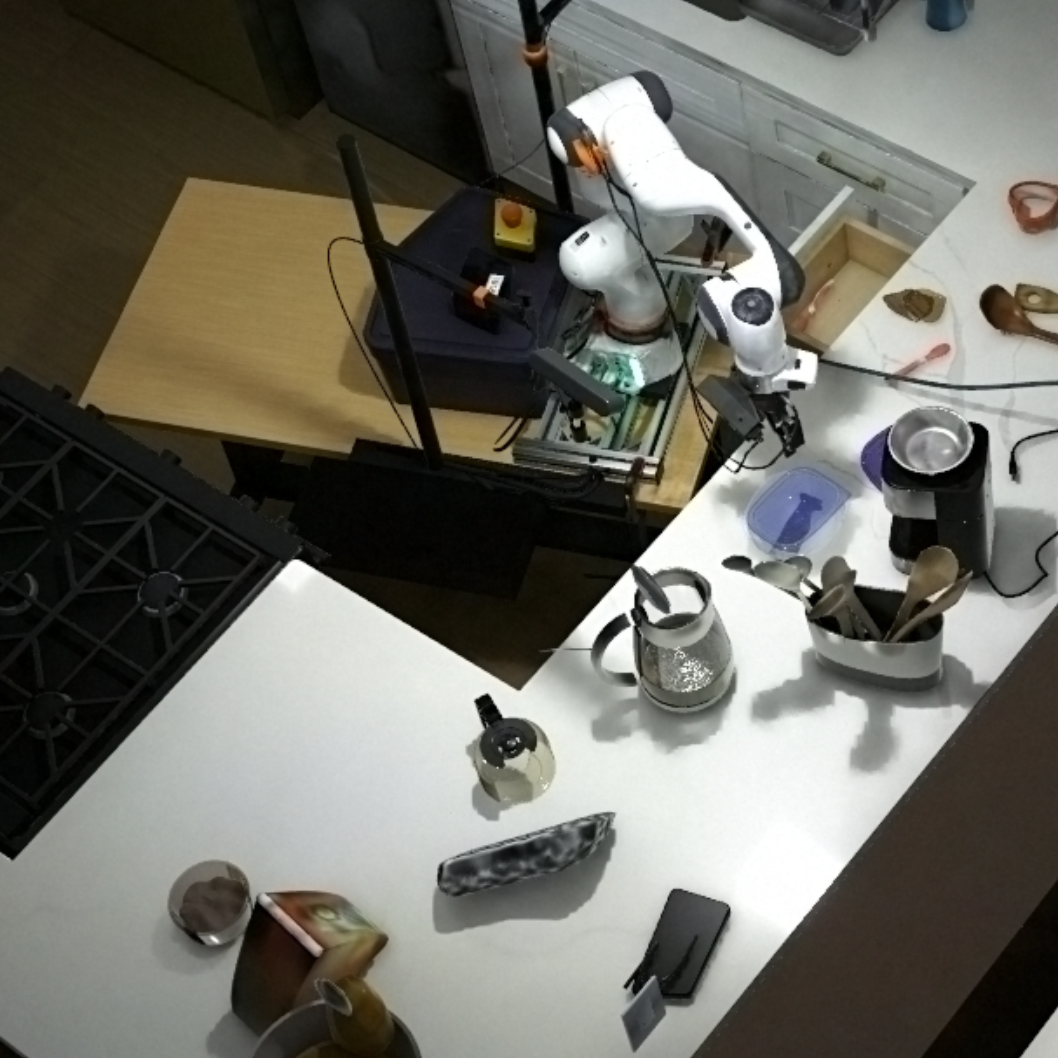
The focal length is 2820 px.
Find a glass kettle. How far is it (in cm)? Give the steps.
Pixel: (673, 671)
Edges: (632, 638), (724, 630)
Size in the image = sqrt((724 - 632)^2 + (638 - 630)^2) = 92 px
Real size ≈ 15.0 cm
Distance from the camera = focal length * real size / size in the image = 2820 * 15.0 / 92 = 459.8 cm
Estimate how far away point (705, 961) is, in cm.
431.5
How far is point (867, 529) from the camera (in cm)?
476.9
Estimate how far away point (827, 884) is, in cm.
437.9
